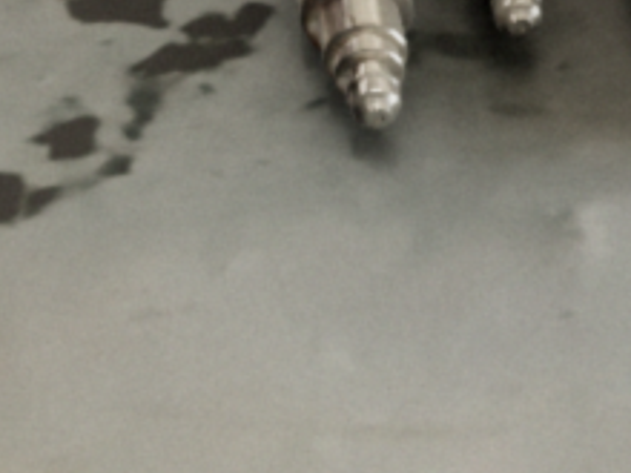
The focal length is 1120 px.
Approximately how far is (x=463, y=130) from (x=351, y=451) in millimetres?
74

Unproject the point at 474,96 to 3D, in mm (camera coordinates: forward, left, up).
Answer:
(225, -32, 29)

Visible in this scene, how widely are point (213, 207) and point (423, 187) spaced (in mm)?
39

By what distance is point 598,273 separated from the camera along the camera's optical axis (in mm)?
195

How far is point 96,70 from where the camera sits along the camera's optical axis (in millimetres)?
232

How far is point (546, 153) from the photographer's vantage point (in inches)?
8.44

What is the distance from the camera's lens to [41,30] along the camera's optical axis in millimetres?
240

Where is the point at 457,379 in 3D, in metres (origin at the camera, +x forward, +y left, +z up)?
(0.182, -0.023, -0.023)

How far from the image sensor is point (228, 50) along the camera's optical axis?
0.235 meters

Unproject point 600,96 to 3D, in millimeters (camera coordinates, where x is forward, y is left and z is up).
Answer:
(225, -59, 29)

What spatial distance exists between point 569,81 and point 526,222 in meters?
0.041

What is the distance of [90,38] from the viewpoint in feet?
0.782

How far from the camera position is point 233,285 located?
19.5 centimetres

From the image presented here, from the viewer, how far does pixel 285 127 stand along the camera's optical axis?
0.220 m

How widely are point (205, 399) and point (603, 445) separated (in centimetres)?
6.3

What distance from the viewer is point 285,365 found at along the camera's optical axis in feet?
0.605
